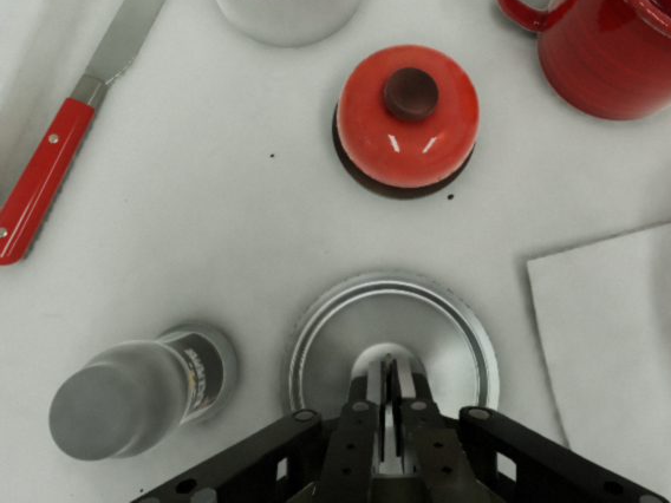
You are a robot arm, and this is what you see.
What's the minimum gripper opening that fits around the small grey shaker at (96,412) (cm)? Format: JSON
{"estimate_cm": 3.7}
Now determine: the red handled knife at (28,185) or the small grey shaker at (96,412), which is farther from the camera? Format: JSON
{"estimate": "red handled knife"}
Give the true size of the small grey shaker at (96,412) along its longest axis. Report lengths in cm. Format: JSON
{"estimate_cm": 7.4}
